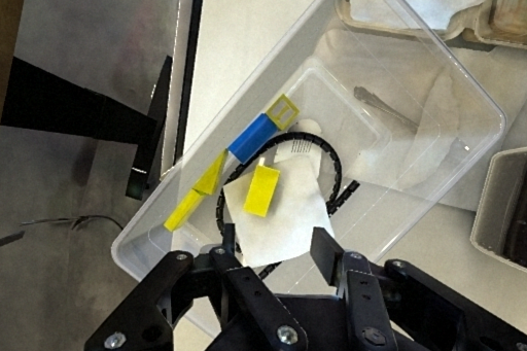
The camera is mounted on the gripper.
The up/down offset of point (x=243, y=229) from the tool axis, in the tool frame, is 61 mm down.
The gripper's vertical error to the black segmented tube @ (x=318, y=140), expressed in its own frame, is 57 mm up.
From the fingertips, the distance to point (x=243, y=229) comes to 160 mm.
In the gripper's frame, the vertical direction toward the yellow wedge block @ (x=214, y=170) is up.
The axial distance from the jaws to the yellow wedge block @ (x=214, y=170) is 131 mm.
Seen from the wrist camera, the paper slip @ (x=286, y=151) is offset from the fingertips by 42 mm to the right.
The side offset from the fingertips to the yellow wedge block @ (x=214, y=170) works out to 50 mm to the left.
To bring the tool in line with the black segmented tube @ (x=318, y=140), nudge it right.
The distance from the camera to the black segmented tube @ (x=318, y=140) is 300 mm.
